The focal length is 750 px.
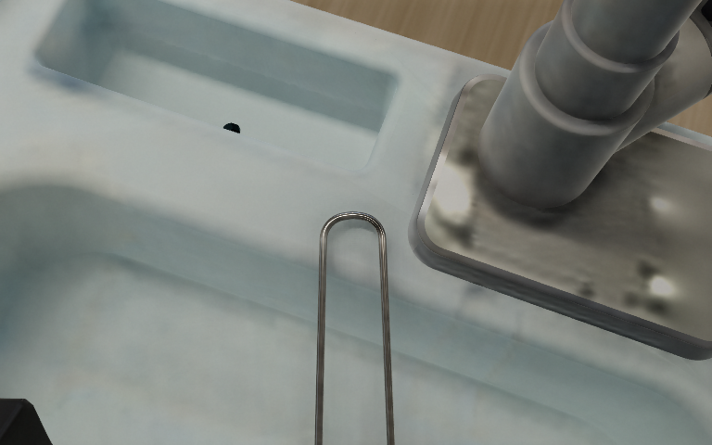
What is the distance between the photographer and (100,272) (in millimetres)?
239

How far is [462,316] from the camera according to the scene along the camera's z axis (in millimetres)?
184

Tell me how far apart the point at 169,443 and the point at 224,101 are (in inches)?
4.21

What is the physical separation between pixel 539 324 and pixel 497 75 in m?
0.07

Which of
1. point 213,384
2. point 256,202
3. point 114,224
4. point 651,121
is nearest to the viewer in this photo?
point 651,121

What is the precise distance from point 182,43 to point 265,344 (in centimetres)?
9.6

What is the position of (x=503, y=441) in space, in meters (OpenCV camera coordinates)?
(0.045, 0.067, 0.228)

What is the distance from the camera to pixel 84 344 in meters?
0.23

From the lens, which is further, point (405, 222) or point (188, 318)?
point (188, 318)

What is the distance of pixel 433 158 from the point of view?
192mm

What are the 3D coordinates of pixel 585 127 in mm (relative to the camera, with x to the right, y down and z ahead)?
(45, -19, 148)

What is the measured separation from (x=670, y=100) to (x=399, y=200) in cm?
6.7

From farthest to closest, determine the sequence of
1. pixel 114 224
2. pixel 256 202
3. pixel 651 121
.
pixel 114 224 → pixel 256 202 → pixel 651 121

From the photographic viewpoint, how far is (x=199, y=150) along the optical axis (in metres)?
0.19

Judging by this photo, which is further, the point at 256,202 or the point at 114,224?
the point at 114,224

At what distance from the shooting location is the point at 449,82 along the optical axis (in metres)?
0.20

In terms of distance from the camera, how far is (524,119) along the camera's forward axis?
0.15 metres

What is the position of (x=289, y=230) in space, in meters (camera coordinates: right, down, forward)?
(-0.017, 0.002, 0.187)

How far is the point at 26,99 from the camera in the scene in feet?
0.64

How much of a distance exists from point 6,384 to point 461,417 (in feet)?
0.45

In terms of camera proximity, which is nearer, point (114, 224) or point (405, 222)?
point (405, 222)

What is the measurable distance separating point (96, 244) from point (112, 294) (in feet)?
0.06

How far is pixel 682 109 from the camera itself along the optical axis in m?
0.17
